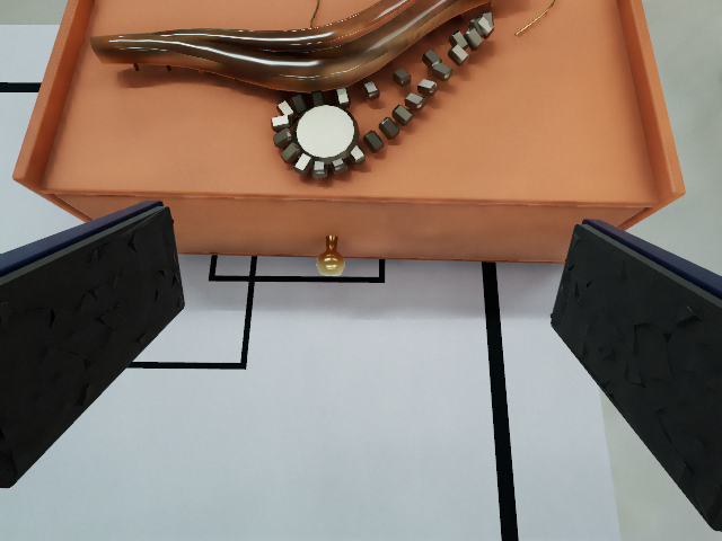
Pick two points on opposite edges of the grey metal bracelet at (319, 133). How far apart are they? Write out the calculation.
Physical span ≈ 3.3 cm
Edge pixels: (275, 145), (357, 123)
Apparent span = sqrt((357 - 275)^2 + (145 - 123)^2) = 85 px
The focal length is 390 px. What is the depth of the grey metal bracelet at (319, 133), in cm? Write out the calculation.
Depth = focal length * physical span / apparent span = 390 * 3.3 / 85 = 15.1 cm
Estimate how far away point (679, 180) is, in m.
0.142
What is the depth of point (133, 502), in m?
0.189
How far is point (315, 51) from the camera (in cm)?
15.2
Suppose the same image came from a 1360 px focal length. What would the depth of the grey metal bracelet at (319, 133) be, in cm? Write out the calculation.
Depth = focal length * physical span / apparent span = 1360 * 3.3 / 85 = 52.8 cm
